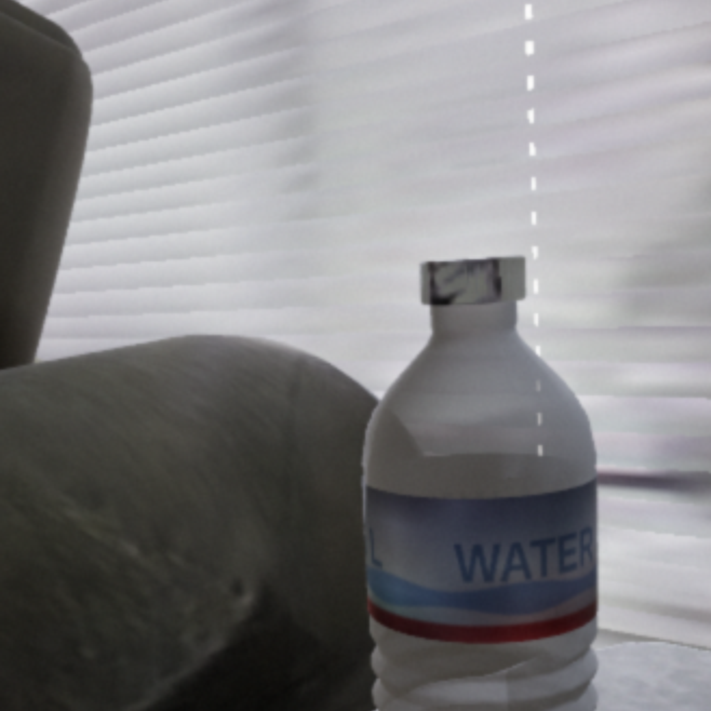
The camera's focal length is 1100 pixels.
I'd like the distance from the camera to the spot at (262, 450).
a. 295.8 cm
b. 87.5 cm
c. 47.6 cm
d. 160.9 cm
c
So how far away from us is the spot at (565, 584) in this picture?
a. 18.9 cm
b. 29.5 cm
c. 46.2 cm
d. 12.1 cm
b
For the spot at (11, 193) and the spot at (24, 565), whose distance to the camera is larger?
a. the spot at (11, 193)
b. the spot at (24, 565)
a
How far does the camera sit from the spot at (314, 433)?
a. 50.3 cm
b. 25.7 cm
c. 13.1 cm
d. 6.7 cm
a
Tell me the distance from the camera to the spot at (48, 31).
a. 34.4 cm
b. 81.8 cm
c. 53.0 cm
c
